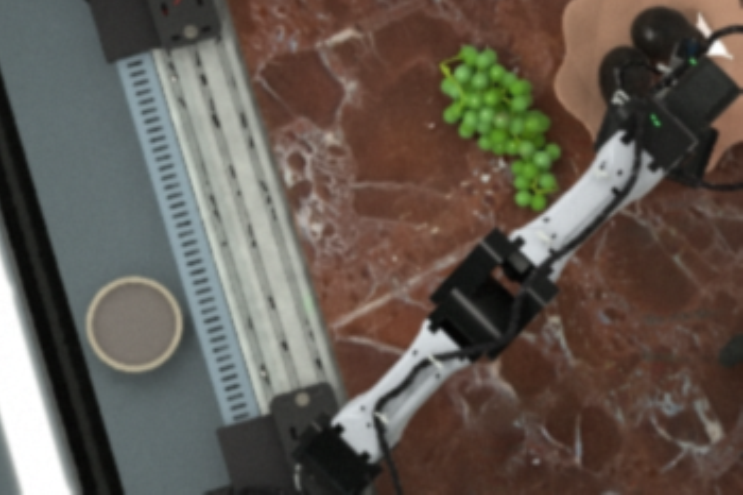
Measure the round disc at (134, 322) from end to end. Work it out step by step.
True size: about 10.3 cm
Opposite edges: (134, 276), (134, 371)
Apparent size = 371 - 276 = 95 px
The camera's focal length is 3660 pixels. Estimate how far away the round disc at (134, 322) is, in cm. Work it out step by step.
Depth = focal length * true size / apparent size = 3660 * 10.3 / 95 = 396.8 cm
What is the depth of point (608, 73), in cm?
399.2
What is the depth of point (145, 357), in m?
3.969
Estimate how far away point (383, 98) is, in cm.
404.8
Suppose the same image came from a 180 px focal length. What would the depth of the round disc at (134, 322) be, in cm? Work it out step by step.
Depth = focal length * true size / apparent size = 180 * 10.3 / 95 = 19.5 cm
